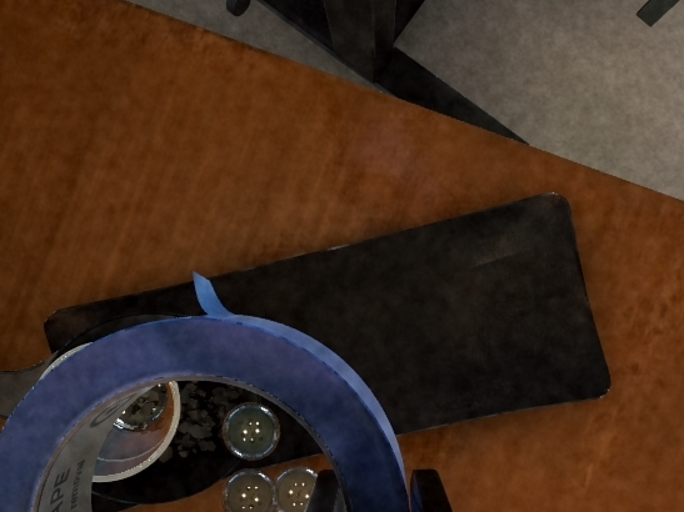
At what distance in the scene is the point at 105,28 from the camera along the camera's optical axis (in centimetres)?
31.6

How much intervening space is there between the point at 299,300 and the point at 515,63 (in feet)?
3.104

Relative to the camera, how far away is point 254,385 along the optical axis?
0.135m

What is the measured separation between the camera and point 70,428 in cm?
13.8

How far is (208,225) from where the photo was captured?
304mm

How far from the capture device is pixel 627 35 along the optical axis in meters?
1.056

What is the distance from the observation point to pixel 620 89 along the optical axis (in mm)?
1050

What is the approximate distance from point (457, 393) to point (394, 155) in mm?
130

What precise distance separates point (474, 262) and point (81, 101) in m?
0.227

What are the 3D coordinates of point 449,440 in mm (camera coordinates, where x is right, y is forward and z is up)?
(58, 286, -99)

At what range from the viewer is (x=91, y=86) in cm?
31.4

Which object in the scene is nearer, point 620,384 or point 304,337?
point 304,337

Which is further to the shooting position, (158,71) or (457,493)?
(158,71)

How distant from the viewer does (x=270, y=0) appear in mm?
1004

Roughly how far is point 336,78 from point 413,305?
129 mm

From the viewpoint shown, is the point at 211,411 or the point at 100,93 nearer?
the point at 211,411

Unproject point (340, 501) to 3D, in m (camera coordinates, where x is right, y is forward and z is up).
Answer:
(0.000, 0.135, -0.062)
